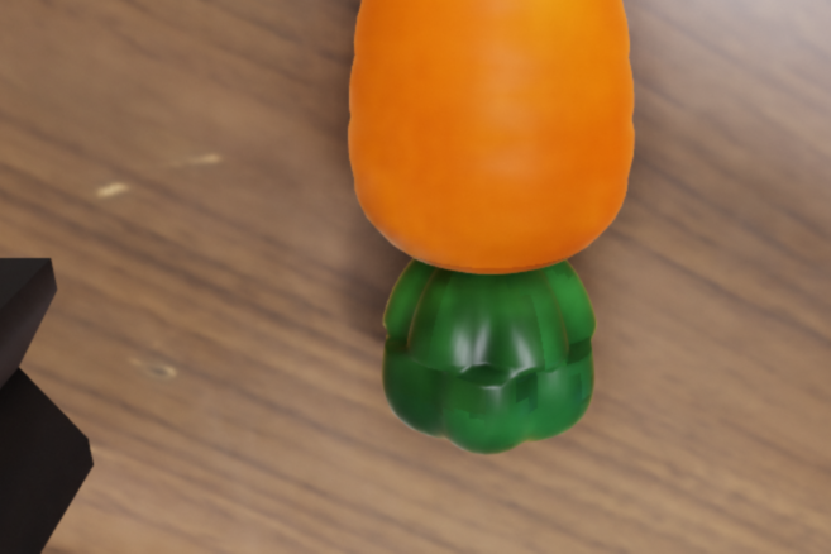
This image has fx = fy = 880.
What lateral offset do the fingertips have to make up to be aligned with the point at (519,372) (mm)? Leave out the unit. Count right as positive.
+6
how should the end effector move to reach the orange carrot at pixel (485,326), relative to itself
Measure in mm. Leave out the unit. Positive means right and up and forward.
+1, -23, +36
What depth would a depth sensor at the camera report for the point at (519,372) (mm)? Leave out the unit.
120
